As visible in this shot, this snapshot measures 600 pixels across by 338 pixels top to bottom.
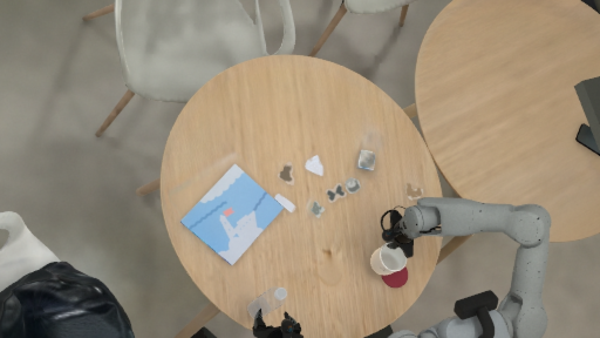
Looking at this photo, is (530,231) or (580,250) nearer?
(530,231)

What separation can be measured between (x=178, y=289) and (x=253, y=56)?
86.6 cm

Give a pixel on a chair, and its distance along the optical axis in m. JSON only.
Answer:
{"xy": [358, 6], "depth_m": 5.235}

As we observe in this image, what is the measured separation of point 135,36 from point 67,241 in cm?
76.0

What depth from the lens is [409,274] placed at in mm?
4585

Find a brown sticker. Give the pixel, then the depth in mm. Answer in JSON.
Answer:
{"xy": [285, 173], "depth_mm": 4536}

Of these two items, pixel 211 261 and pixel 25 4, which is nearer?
pixel 211 261

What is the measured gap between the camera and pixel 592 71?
200.52 inches

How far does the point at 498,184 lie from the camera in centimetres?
480.7

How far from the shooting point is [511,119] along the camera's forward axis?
4907mm

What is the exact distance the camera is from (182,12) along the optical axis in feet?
16.352

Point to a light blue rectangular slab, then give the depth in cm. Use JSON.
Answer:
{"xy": [245, 207], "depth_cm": 444.8}

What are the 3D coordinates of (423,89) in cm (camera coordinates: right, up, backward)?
(41.0, 26.2, -481.8)

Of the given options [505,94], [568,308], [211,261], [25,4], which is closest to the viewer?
[211,261]

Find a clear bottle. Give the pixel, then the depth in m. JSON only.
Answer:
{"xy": [263, 302], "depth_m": 4.221}

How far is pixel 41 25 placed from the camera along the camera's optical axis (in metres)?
5.269

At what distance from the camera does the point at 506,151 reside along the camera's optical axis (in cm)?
485.9

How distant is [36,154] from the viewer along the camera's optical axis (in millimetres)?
5110

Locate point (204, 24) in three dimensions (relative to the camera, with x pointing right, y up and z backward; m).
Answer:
(-0.329, 0.499, -5.002)

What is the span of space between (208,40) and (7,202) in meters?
0.890

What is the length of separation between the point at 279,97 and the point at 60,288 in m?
0.919
